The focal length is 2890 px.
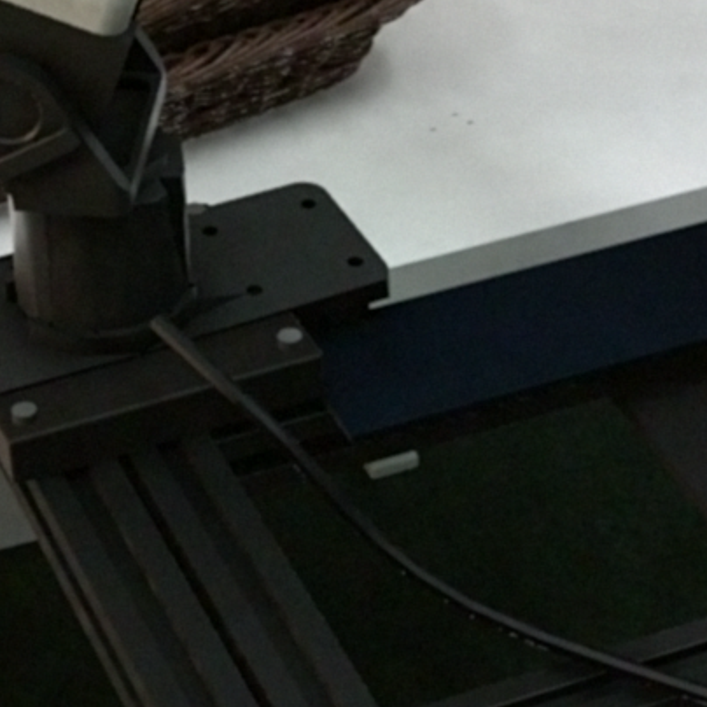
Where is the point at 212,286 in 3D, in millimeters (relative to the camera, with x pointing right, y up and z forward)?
(-50, 24, 1036)

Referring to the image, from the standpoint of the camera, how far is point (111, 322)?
3.281 ft

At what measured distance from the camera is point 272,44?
1.21m

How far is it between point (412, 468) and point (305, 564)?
137mm

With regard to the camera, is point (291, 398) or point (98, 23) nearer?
point (98, 23)

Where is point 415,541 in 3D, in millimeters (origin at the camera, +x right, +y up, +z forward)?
(47, -141, 2171)

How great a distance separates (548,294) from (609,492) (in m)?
1.17

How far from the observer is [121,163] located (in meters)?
0.98

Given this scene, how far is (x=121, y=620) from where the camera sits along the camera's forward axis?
0.93 metres

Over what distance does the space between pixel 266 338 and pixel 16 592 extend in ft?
3.76

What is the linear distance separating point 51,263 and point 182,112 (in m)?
0.26

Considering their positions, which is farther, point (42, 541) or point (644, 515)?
point (644, 515)

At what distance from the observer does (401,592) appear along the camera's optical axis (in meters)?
2.13

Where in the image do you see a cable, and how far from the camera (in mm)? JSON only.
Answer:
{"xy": [405, 566], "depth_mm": 963}

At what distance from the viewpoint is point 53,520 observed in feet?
3.19

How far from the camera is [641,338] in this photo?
1.04 metres

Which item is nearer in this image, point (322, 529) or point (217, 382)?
point (217, 382)

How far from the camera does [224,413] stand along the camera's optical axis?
3.289ft
